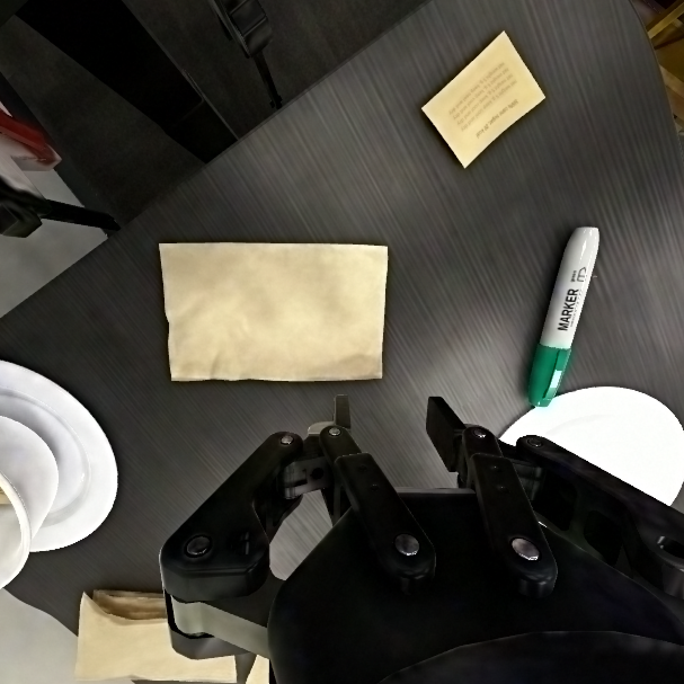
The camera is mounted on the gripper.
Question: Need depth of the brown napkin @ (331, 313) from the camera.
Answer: 23 centimetres

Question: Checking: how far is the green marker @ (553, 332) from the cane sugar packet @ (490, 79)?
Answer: 17 centimetres

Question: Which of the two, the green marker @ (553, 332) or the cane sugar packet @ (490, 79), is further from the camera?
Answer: The green marker

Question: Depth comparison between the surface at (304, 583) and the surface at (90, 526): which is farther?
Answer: The surface at (90, 526)

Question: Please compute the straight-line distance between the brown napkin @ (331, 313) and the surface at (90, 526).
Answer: 29 centimetres

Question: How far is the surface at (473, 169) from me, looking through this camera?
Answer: 21 centimetres

